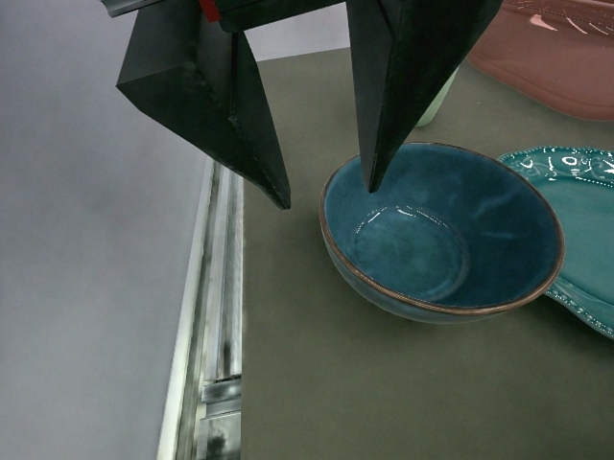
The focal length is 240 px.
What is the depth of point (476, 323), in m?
0.171
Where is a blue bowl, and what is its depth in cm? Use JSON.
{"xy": [457, 260], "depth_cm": 19.2}
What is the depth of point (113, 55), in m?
0.208
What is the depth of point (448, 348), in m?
0.163
